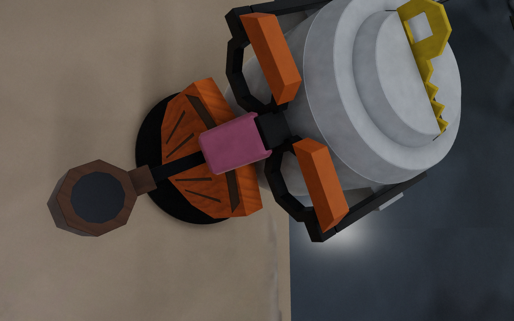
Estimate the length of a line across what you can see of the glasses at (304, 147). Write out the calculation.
Actual size ≈ 9.4 cm
Endpoints: (230, 10), (347, 226)
Apparent size = √((347 - 230)² + (226 - 10)²) = 246 px
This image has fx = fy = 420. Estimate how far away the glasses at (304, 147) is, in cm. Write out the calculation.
Depth = focal length × actual size / apparent size = 420 × 9.4 / 246 = 16.0 cm
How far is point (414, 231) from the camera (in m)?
1.783
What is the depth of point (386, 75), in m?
0.146
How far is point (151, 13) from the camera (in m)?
0.322
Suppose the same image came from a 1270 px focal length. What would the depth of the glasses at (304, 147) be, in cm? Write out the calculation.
Depth = focal length × actual size / apparent size = 1270 × 9.4 / 246 = 48.5 cm
